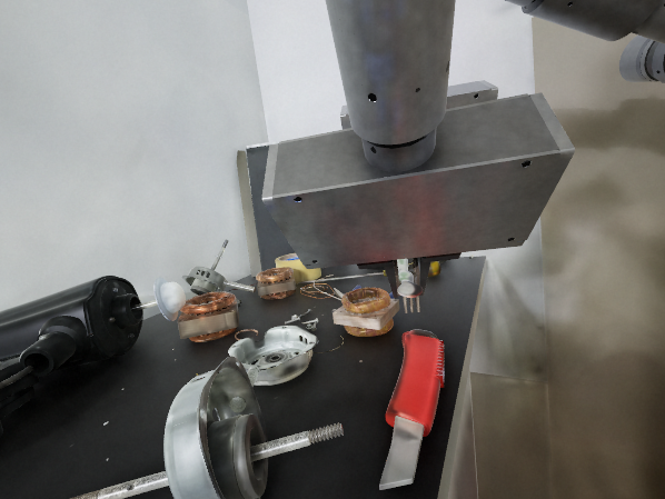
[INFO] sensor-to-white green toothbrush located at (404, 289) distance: 26.7 cm
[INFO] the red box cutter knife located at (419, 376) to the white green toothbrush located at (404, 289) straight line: 7.9 cm
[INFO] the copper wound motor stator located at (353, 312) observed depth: 39.6 cm
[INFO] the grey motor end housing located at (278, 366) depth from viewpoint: 30.6 cm
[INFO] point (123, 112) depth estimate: 57.9 cm
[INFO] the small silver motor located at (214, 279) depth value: 62.0 cm
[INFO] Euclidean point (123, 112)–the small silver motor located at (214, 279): 34.9 cm
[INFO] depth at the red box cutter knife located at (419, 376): 27.9 cm
